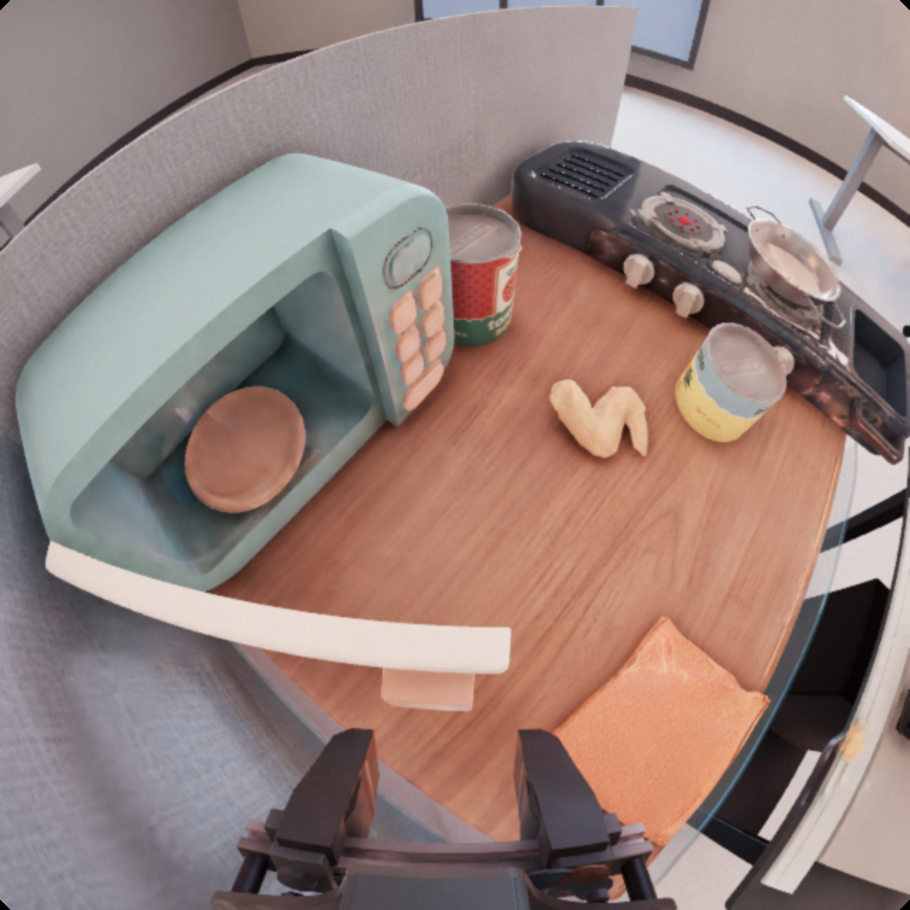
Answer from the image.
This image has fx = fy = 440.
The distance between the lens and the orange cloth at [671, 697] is 201 mm.
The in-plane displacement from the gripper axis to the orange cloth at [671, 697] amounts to 126 mm to the right and 56 mm down.
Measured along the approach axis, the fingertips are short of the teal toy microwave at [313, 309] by 123 mm.
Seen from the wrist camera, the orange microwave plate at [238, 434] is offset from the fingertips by 130 mm to the left.
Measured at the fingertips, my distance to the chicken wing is 213 mm.
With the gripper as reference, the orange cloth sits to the right.
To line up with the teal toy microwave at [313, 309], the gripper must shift left.
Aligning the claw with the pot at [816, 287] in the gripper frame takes 323 mm to the right and 217 mm up.
